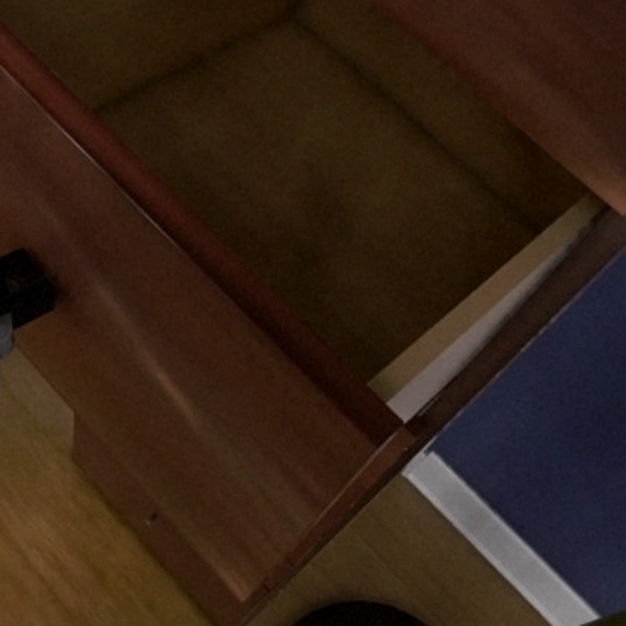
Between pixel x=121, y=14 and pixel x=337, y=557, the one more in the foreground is pixel x=121, y=14.
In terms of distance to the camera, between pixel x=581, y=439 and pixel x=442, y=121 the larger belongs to pixel x=581, y=439.
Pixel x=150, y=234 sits 28.5 cm from the camera.
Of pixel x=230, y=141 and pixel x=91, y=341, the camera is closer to pixel x=91, y=341.
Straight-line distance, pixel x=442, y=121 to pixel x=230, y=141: 17.6 cm.
